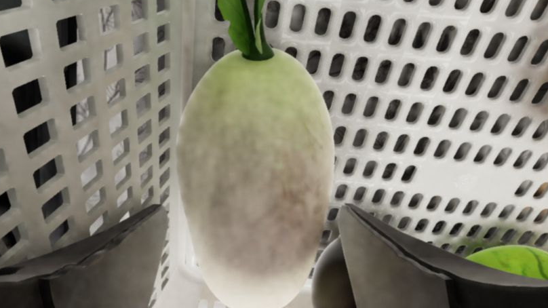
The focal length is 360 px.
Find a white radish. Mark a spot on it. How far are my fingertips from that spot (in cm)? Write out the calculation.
Where the fingertips would meet: pixel (252, 200), depth ≈ 14.2 cm
White radish: pixel (280, 145), depth ≈ 10.4 cm
Forward = object depth - fingertip depth = 10.4 - 14.2 = -3.8 cm
Right of the fingertips ≈ 0.8 cm
Down from the fingertips ≈ -2.2 cm
Distance = sqrt(forward^2 + right^2 + down^2) = sqrt((-3.8)^2 + 0.8^2 + (-2.2)^2) = 4.5 cm
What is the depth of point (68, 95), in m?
0.085
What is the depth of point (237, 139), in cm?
10.4
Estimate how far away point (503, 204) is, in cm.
17.9
